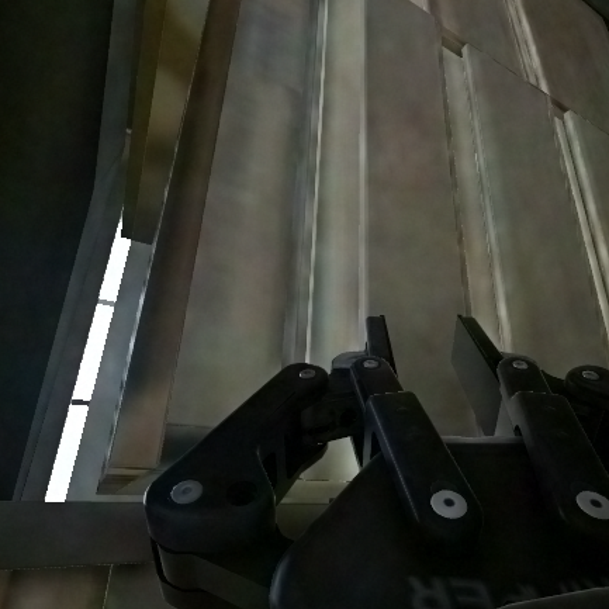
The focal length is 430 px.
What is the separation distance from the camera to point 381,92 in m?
0.305

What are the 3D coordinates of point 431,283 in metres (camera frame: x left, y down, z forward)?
(-0.080, -0.012, 0.253)

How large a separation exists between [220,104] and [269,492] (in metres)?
0.218

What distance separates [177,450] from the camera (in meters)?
0.185

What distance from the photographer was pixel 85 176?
1.058m

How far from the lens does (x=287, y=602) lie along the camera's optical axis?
6.3 centimetres

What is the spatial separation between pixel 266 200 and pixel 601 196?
35.7 centimetres

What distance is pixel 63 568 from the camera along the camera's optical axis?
15.9 centimetres

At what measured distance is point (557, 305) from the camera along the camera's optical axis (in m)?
0.302

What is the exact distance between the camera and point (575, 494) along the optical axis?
0.220ft

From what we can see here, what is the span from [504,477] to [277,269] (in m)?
0.176

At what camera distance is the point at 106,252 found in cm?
148.0

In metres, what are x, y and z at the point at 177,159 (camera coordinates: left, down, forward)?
(0.057, -0.068, 0.218)

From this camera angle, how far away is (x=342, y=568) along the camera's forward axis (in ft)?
0.216

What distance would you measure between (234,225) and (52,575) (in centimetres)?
16.8

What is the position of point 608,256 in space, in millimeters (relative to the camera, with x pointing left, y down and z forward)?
(-284, -44, 364)
